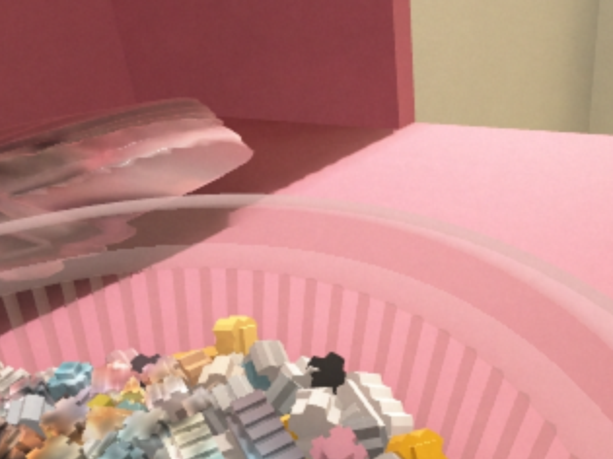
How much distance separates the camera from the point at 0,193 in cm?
19.0

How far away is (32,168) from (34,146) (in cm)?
3.3

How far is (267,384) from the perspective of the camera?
0.110m

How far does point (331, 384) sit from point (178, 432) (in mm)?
27

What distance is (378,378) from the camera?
105 mm

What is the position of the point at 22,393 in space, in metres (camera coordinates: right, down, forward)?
(-0.050, 0.029, 0.108)

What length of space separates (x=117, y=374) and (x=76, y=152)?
0.120 meters

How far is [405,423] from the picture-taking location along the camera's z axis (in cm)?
9.7

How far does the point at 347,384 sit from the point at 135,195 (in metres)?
0.139

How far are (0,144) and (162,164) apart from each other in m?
0.066

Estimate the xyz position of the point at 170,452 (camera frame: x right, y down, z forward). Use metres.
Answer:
(-0.020, 0.033, 0.091)

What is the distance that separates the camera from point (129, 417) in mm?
100

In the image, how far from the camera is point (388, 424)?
9.6cm

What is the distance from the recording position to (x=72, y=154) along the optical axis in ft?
0.686

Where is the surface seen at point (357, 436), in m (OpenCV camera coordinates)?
(0.008, 0.031, 0.094)

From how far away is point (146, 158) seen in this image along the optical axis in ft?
0.711

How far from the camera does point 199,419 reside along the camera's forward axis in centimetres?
9.4
